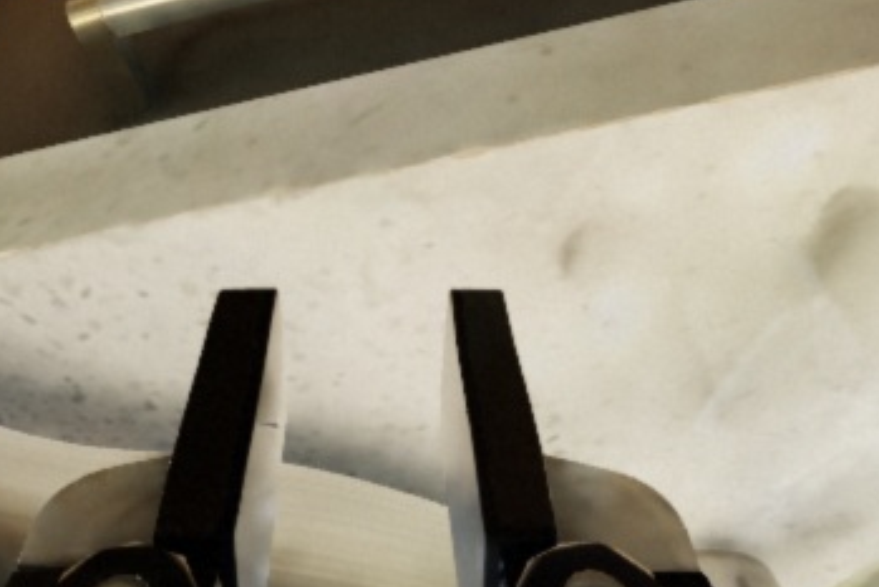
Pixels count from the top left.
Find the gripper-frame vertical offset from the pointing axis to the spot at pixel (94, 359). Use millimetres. Down: 55 millimetres
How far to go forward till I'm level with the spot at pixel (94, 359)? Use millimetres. 61 millimetres
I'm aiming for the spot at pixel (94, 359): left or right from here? Left
